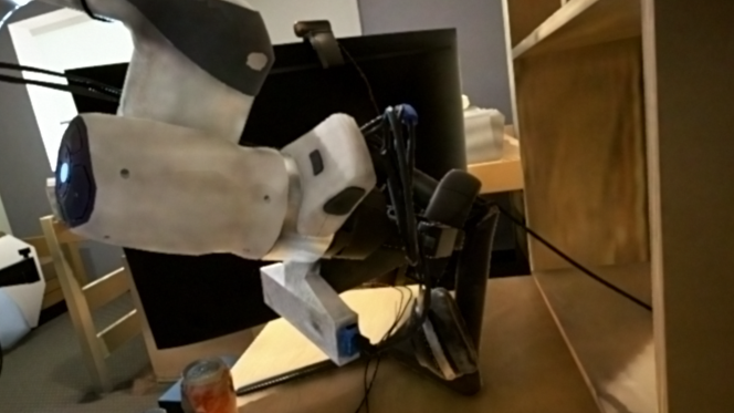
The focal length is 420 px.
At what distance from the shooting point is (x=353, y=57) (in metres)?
0.676

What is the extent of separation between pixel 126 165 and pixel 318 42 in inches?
18.87

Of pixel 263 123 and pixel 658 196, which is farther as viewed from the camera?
pixel 263 123

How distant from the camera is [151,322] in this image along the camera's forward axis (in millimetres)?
622

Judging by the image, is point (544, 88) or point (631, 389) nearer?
point (631, 389)

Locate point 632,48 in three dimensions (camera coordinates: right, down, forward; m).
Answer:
(0.503, -0.301, 0.803)

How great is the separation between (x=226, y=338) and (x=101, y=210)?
6.645 feet

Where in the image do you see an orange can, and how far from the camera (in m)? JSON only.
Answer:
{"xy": [203, 391], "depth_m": 0.533}

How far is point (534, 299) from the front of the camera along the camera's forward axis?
2.747 ft

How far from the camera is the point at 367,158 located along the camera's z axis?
29.2 cm

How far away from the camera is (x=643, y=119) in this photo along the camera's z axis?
0.827 metres

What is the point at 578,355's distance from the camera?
62.1 cm

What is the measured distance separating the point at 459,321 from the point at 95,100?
21.51 inches

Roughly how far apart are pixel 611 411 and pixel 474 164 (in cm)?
112.9

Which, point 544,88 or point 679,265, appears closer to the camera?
point 679,265

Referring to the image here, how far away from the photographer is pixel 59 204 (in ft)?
0.801

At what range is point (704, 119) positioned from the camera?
287mm

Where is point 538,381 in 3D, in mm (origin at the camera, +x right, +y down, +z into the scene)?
(244, 248, 604)
